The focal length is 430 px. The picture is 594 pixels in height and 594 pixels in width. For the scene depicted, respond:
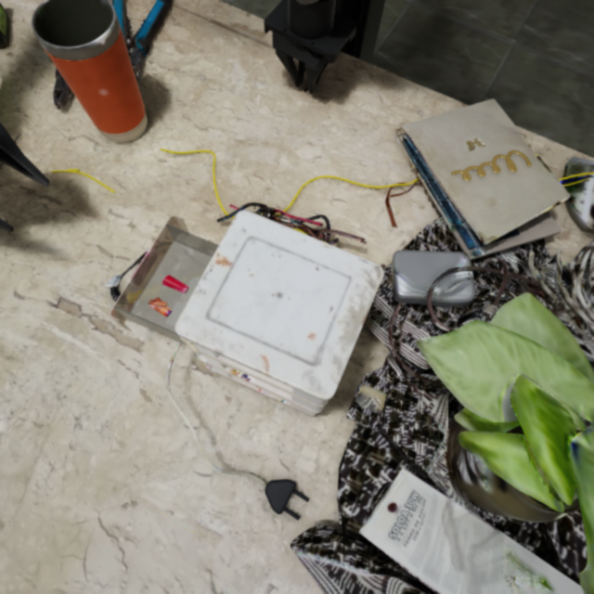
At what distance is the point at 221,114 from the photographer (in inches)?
24.42

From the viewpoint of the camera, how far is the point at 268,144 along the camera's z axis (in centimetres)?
60.5

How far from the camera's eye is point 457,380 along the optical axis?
0.991 feet

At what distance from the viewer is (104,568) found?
42.1cm

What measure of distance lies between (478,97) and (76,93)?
149.3 cm

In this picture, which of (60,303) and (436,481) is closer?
(436,481)

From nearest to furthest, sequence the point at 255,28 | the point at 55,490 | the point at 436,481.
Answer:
the point at 436,481
the point at 55,490
the point at 255,28

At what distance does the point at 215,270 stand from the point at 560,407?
266 millimetres

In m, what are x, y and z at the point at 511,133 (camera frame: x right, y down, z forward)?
(0.284, -0.216, 0.570)

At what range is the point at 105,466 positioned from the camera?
1.485 ft

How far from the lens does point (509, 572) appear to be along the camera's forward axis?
0.36 meters

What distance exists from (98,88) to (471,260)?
480 mm

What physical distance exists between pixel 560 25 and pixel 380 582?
2142mm

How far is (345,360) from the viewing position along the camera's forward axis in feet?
1.13

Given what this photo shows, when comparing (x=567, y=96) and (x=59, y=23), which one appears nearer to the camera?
(x=59, y=23)

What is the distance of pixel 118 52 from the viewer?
483 millimetres

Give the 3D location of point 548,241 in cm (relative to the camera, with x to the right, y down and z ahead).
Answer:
(32.9, -7.2, 56.4)
